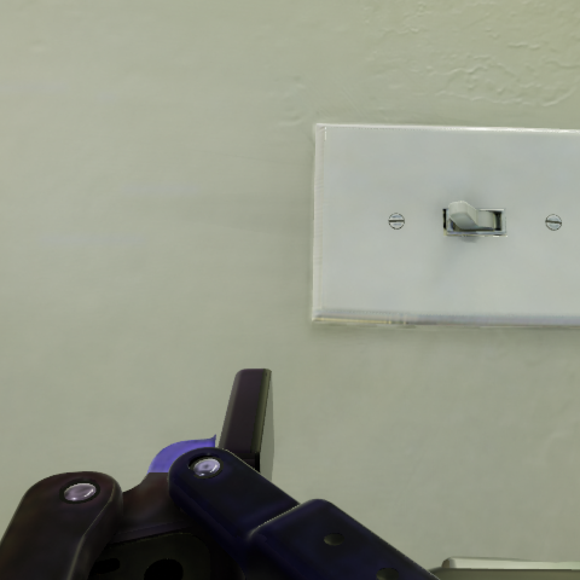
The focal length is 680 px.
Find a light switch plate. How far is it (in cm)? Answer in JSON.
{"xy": [367, 197], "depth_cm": 26.2}
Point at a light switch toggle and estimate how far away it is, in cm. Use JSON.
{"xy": [475, 221], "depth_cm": 25.9}
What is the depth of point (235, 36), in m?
0.282
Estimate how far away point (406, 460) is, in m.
0.243
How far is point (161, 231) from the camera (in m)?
0.260
